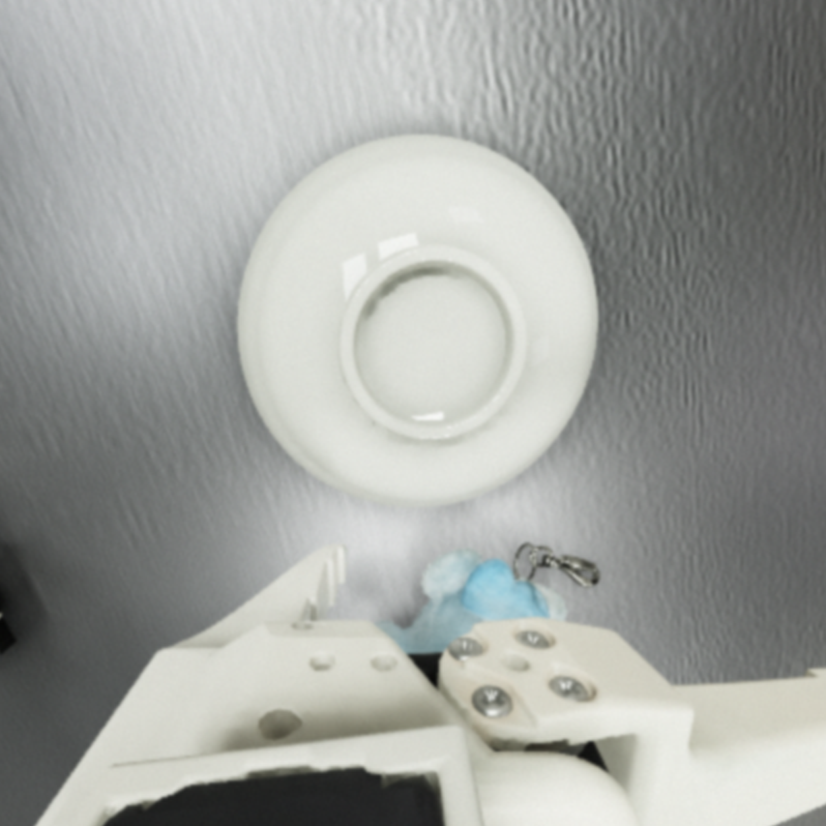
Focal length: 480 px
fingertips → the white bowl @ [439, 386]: 2.0 in
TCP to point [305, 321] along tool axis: 0.6 in
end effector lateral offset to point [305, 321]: left 1.1 in
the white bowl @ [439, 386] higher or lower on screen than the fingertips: higher
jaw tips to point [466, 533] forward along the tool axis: 2.4 in
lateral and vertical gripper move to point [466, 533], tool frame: right 1.2 in; down 0.9 in
